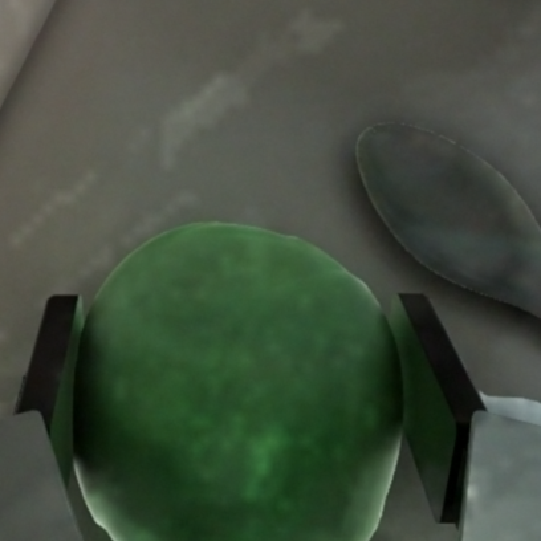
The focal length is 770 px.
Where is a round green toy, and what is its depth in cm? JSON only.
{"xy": [223, 456], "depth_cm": 12.0}
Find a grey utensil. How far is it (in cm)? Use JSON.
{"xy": [484, 218], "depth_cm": 20.8}
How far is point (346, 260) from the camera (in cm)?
20.3
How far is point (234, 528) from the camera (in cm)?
12.0
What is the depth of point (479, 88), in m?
0.246
